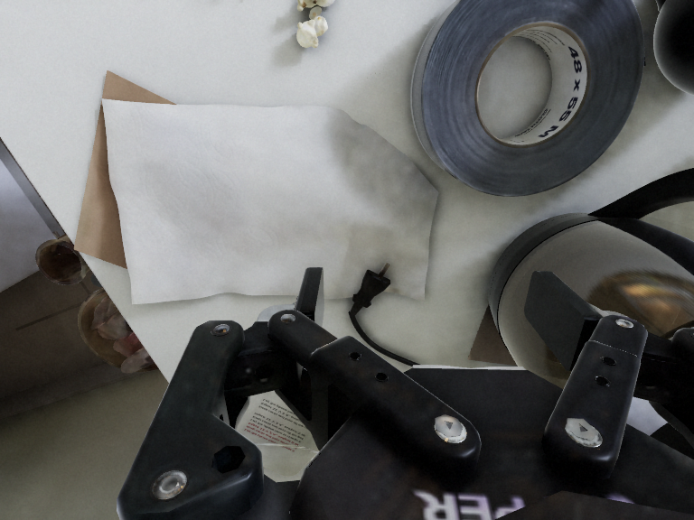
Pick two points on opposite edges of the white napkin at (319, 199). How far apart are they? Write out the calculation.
True size ≈ 27.8 cm
Edge pixels: (116, 201), (437, 199)
Size in the image = √((437 - 116)² + (201 - 199)²) = 321 px
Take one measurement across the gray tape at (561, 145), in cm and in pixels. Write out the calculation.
True size ≈ 15.9 cm
Edge pixels: (410, 98), (637, 98)
Size in the image = 637 - 410 = 227 px
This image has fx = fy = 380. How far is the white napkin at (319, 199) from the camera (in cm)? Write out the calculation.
Depth = focal length × true size / size in the image = 380 × 27.8 / 321 = 32.9 cm
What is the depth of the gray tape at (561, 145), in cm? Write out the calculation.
Depth = focal length × true size / size in the image = 380 × 15.9 / 227 = 26.6 cm
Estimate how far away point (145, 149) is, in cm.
31.5
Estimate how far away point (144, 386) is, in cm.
111.1
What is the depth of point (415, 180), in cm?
33.0
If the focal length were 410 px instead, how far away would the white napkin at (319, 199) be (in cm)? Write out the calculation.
Depth = focal length × true size / size in the image = 410 × 27.8 / 321 = 35.5 cm
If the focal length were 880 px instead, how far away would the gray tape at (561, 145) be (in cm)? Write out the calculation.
Depth = focal length × true size / size in the image = 880 × 15.9 / 227 = 61.6 cm
